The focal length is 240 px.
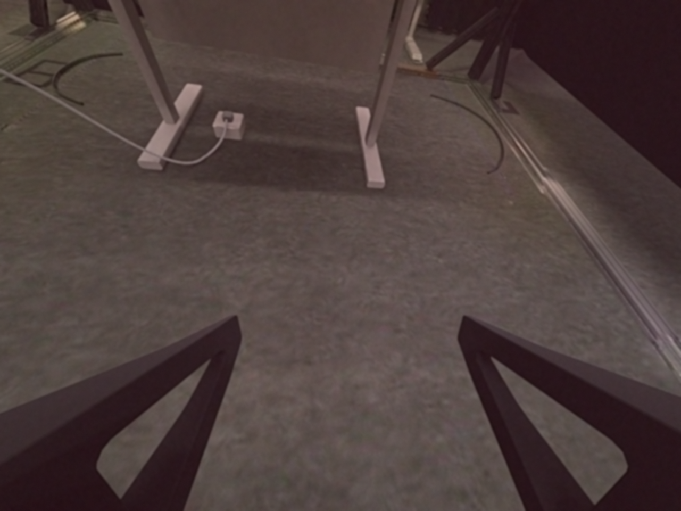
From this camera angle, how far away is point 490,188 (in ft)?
3.110

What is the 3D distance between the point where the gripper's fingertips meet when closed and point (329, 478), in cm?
47.4

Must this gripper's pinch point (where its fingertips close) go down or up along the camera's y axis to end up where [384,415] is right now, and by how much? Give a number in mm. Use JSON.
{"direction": "down", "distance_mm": 291}

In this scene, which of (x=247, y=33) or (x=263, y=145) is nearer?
(x=247, y=33)

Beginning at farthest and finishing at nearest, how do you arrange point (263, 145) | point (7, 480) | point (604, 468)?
point (263, 145)
point (604, 468)
point (7, 480)

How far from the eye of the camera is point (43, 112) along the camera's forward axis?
802mm

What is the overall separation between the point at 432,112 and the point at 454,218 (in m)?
0.744

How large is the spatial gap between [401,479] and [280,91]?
1416 mm

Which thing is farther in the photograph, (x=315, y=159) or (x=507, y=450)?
(x=315, y=159)

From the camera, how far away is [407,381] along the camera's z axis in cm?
51.9

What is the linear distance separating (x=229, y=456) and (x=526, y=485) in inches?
19.94

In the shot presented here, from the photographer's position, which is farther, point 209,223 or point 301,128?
point 301,128

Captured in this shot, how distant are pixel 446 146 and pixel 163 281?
1.169 metres

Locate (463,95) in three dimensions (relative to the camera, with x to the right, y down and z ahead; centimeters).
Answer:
(72.9, -95.4, 141.1)

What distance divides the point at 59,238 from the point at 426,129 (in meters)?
1.342

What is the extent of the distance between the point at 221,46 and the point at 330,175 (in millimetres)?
473

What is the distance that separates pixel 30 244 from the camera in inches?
21.91

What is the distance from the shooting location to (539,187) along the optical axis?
1.004 m

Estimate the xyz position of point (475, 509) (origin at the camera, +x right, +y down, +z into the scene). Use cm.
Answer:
(24.1, 45.3, 42.3)

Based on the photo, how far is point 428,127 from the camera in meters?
1.138

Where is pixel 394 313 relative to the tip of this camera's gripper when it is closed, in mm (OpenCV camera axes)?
(132, 114, 493)

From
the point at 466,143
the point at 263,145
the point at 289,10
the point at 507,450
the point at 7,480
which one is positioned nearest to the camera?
the point at 7,480

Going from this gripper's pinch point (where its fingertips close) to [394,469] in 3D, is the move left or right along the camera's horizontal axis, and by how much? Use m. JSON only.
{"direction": "right", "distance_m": 0.095}

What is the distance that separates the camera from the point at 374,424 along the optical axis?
1.537 feet

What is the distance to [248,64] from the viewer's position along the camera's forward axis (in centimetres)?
121.0

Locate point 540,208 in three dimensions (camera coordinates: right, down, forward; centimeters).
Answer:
(77.9, -18.1, 92.5)

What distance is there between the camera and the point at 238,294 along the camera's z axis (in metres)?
0.567
